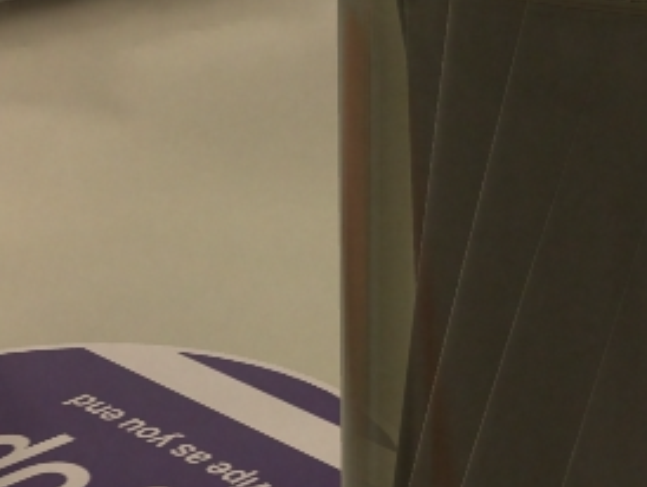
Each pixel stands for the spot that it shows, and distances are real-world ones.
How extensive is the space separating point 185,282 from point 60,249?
3.5cm

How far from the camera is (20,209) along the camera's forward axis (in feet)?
1.693

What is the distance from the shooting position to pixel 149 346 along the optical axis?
0.443m

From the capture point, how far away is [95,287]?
47.2cm

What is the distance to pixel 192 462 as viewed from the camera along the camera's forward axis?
39.5 centimetres

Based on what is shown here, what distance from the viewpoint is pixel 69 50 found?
634 mm

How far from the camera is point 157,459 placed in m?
0.396

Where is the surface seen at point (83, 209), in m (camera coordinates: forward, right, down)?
(0.515, -0.055, -0.008)

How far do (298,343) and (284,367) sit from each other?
1.1 centimetres

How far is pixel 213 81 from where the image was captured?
60.6 cm

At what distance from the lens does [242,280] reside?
0.475m

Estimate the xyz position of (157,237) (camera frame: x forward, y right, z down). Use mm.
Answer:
(498, -37, -1)

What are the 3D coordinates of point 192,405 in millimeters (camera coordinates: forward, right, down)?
(417, -24, 30)

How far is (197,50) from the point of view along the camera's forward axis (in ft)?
2.078
